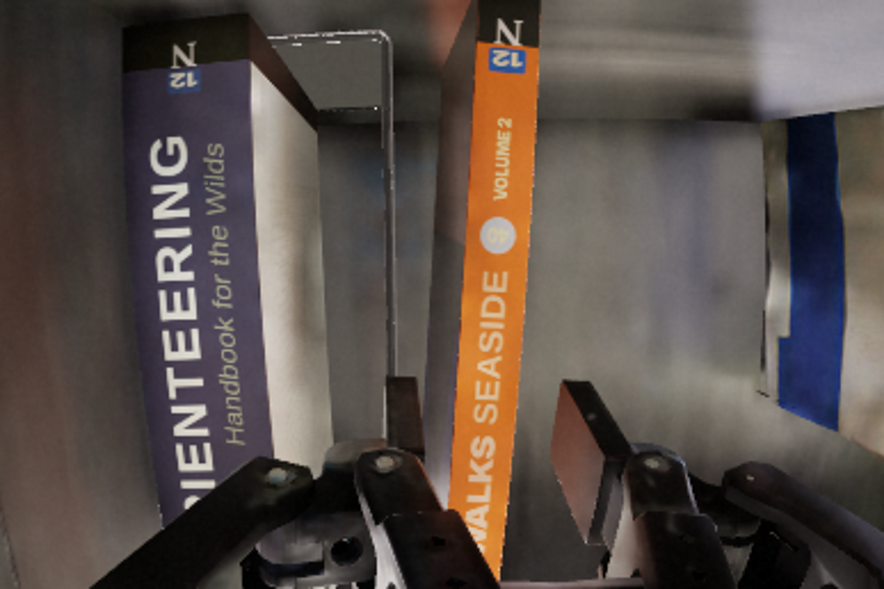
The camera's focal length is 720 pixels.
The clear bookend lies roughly 6 in from the fingertips.
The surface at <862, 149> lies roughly 11 in from the fingertips.
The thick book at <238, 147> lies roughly 3 in from the fingertips.
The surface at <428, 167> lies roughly 12 in from the fingertips.
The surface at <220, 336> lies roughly 3 in from the fingertips.
